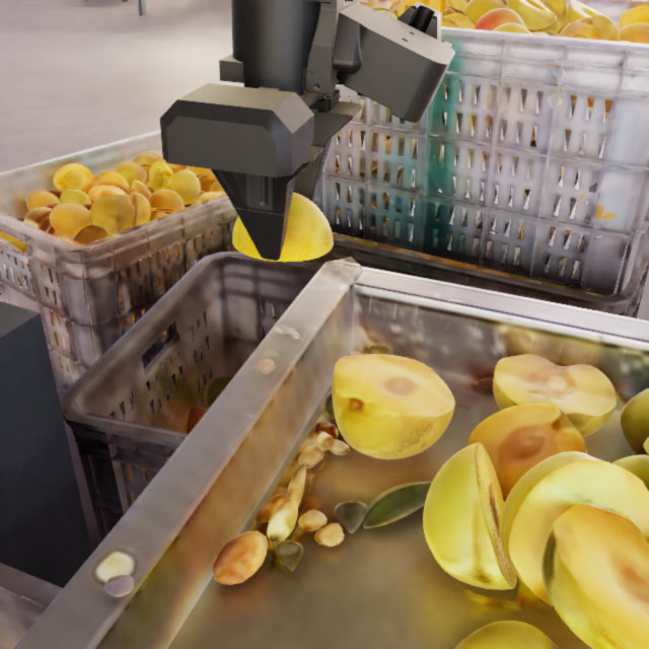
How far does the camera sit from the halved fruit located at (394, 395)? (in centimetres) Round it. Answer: 40
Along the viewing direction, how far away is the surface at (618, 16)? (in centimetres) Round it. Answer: 100
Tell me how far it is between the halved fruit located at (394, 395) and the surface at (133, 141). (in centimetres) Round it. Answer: 109
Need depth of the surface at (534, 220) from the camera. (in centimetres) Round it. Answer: 85
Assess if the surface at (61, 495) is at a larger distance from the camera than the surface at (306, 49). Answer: Yes
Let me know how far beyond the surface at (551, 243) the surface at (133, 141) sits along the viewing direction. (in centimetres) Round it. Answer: 49
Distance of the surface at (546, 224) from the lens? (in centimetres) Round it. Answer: 85
